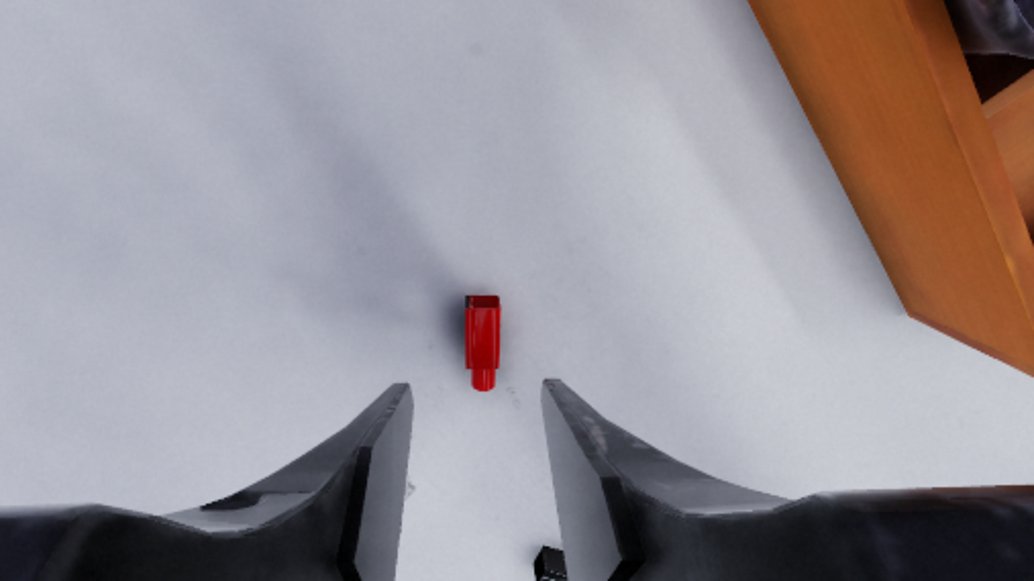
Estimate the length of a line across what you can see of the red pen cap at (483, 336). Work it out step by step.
True span ≈ 3.5 cm
Endpoints: (483, 295), (483, 391)
Span in the image = 391 − 295 = 96 px
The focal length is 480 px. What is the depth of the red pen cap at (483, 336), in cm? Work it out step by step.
Depth = focal length × true span ÷ span in the image = 480 × 3.5 ÷ 96 = 17.5 cm
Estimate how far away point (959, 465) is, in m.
0.208
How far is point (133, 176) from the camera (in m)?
0.151
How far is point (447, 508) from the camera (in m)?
0.210
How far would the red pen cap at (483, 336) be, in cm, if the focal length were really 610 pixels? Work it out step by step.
Depth = focal length × true span ÷ span in the image = 610 × 3.5 ÷ 96 = 22.2 cm
